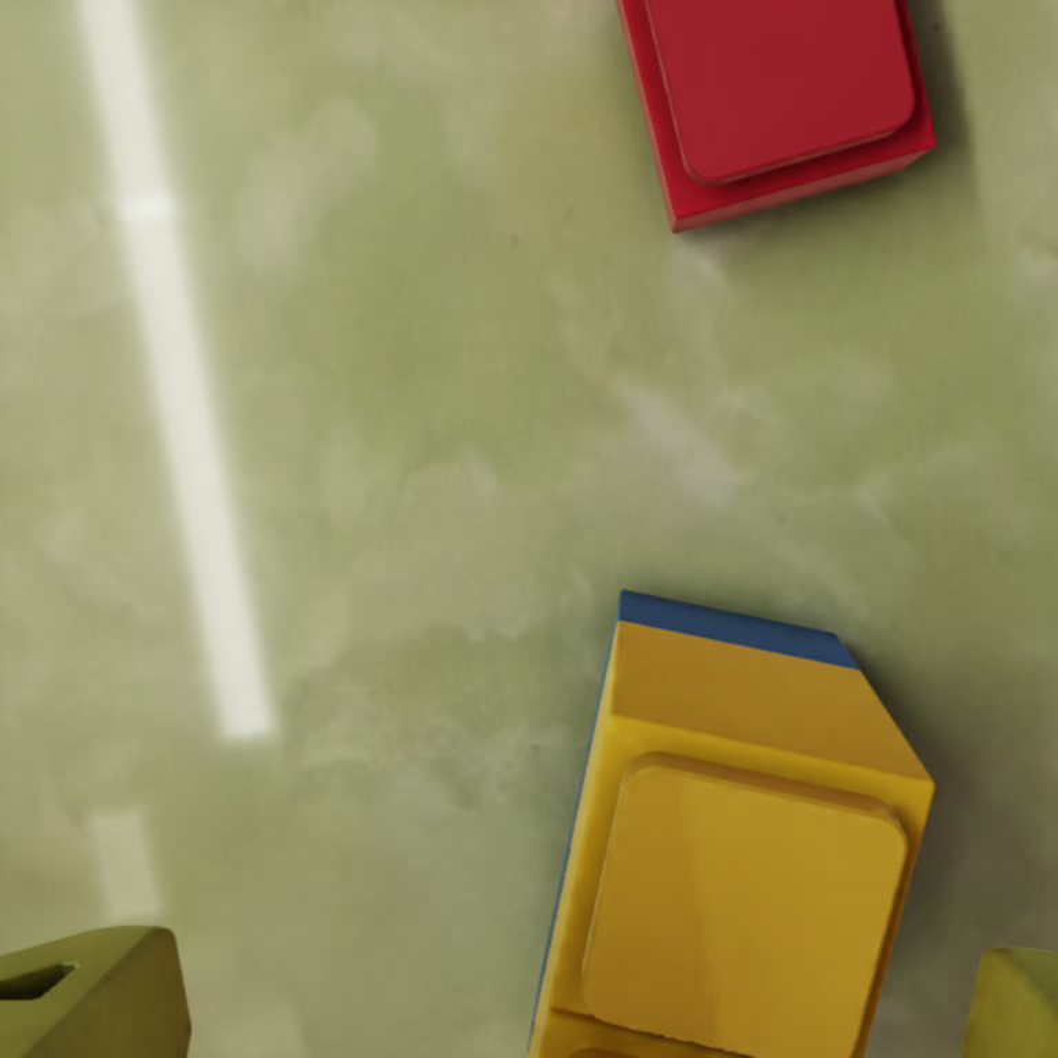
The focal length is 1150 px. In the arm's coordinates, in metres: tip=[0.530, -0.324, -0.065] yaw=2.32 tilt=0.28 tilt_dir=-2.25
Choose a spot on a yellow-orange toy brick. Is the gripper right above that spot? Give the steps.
Yellow-orange toy brick: at (741, 780)
Spot straight below the gripper: (582, 882)
Gap right in the picture ~ 0.015 m
Gap up in the picture ~ 0.012 m
Picture right, in the arm's axes = (cos(yaw), sin(yaw)) = (cos(2.32), sin(2.32)) = (-0.681, 0.732)
Picture up, in the arm's axes = (-sin(yaw), cos(yaw)) = (-0.732, -0.681)
Move = gap right * picture right + gap up * picture up = 0.015 * (-0.681, 0.732) + 0.012 * (-0.732, -0.681) = (-0.019, 0.003) m
Target = tip + move = (0.530, -0.324) + (-0.019, 0.003) = (0.511, -0.321) m
Distance to move = sqrt((-0.019)**2 + 0.003**2) = 0.019 m
Lined up (within 0.02 m)? 0.019 < 0.02, so yes
